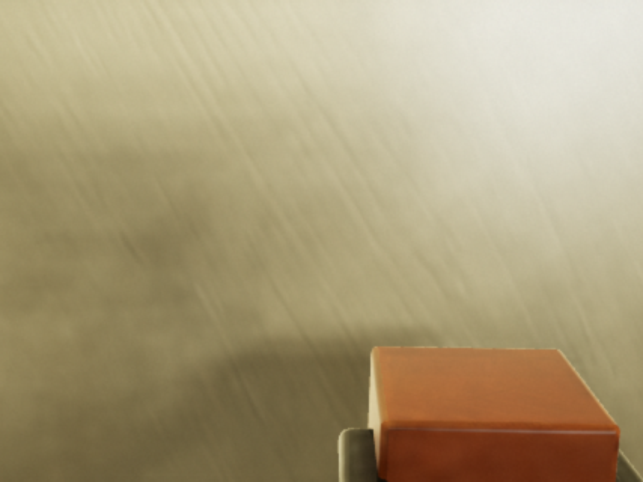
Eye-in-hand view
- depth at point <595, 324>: 230 millimetres
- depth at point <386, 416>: 142 millimetres
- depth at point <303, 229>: 226 millimetres
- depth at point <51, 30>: 216 millimetres
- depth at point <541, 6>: 212 millimetres
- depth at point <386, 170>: 222 millimetres
